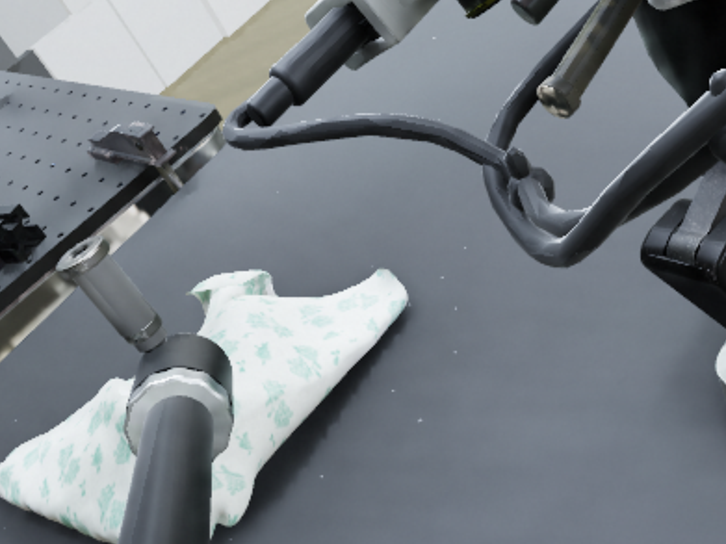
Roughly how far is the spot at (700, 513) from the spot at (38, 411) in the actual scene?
Around 0.432 meters.

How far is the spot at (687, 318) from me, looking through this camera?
Around 0.468 meters.

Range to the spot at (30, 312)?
Around 0.774 meters.

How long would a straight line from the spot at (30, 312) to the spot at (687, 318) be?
Around 0.502 meters.

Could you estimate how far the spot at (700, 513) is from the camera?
Around 0.388 meters.

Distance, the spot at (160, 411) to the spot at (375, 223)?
Around 0.370 meters.

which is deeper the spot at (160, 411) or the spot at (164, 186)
The spot at (164, 186).

